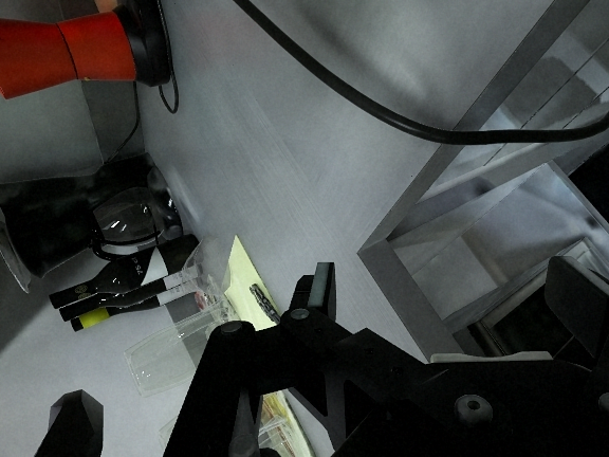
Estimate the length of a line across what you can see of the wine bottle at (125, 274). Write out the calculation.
Real size ≈ 7.3 cm
Endpoints: (119, 258), (131, 290)
Size in the image = √((131 - 119)² + (290 - 258)²) = 34 px
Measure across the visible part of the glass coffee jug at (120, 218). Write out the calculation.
Real size ≈ 12.4 cm
Endpoints: (112, 196), (130, 246)
Size in the image = √((130 - 112)² + (246 - 196)²) = 53 px
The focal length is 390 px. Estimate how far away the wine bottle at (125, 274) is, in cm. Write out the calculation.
Depth = focal length × real size / size in the image = 390 × 7.3 / 34 = 83.7 cm
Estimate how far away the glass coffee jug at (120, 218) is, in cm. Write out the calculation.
Depth = focal length × real size / size in the image = 390 × 12.4 / 53 = 91.2 cm
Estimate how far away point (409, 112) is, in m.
0.266
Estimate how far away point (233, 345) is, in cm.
10.1
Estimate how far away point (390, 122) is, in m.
0.238
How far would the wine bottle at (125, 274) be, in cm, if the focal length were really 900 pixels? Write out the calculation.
Depth = focal length × real size / size in the image = 900 × 7.3 / 34 = 193.2 cm
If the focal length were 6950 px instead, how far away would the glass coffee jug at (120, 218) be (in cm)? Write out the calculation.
Depth = focal length × real size / size in the image = 6950 × 12.4 / 53 = 1626.0 cm
